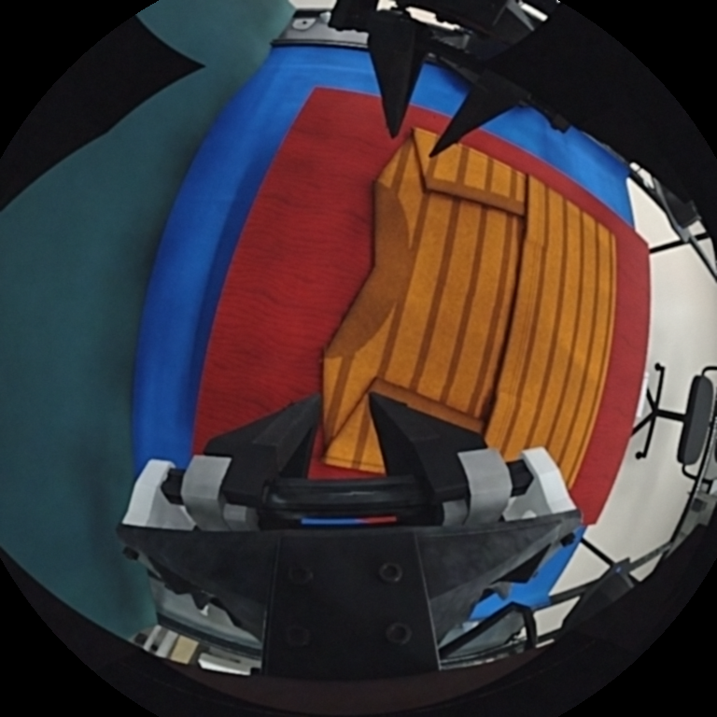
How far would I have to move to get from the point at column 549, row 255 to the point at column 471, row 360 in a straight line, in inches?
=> 5.0 inches
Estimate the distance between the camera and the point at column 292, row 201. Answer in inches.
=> 7.8 inches
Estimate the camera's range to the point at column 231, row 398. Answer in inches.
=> 7.9 inches
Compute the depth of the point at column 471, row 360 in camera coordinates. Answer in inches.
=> 8.1 inches
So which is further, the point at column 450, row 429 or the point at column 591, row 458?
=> the point at column 591, row 458
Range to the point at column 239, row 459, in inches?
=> 3.0 inches
